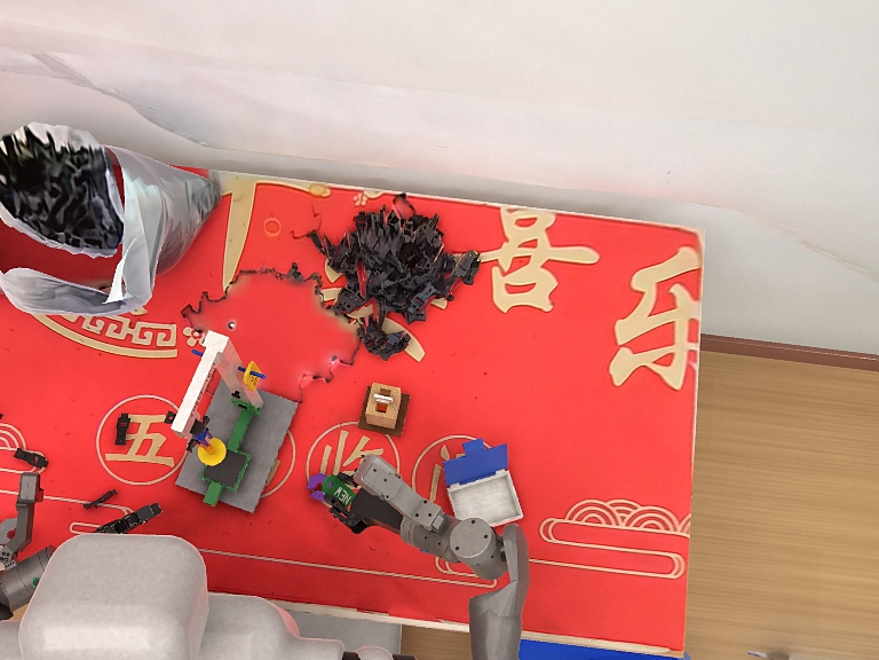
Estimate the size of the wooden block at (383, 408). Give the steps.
Physical size ≈ 7.1 cm
Opposite edges: (362, 404), (406, 414)
Size in the image = √((406 - 362)² + (414 - 404)²) = 45 px
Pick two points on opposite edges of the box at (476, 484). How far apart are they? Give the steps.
Physical size ≈ 10.4 cm
Opposite edges: (446, 491), (510, 477)
Size in the image = √((510 - 446)² + (491 - 477)²) = 66 px
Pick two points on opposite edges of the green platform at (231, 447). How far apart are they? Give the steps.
Physical size ≈ 16.5 cm
Opposite edges: (209, 505), (249, 404)
Size in the image = √((249 - 209)² + (505 - 404)²) = 109 px
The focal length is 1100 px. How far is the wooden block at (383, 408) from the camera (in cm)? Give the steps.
Distance = focal length × physical size / size in the image = 1100 × 7.1 / 45 = 173.6 cm
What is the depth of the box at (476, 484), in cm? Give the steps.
Distance = focal length × physical size / size in the image = 1100 × 10.4 / 66 = 173.3 cm
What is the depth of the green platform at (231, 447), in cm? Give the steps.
Distance = focal length × physical size / size in the image = 1100 × 16.5 / 109 = 166.5 cm
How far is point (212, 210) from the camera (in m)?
1.840
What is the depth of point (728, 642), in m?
2.425
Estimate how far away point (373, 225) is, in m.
1.817
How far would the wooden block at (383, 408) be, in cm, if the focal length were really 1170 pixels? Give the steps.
Distance = focal length × physical size / size in the image = 1170 × 7.1 / 45 = 184.6 cm
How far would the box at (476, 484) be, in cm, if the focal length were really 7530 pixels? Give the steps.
Distance = focal length × physical size / size in the image = 7530 × 10.4 / 66 = 1186.5 cm
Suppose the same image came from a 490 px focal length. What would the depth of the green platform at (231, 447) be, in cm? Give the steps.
Distance = focal length × physical size / size in the image = 490 × 16.5 / 109 = 74.2 cm
